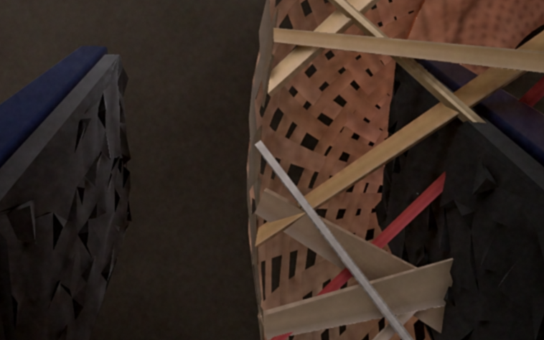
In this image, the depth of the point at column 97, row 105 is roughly 6.8 centimeters.
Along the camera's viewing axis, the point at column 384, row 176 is 9.0 centimeters out.
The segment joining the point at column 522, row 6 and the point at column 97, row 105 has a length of 13.9 centimeters.
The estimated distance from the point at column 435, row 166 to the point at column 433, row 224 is 0.6 centimeters.
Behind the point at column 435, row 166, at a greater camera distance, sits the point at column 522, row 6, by 10.3 centimeters.
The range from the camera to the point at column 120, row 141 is 8.3 centimeters.
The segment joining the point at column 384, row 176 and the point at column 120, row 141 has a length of 3.7 centimeters.
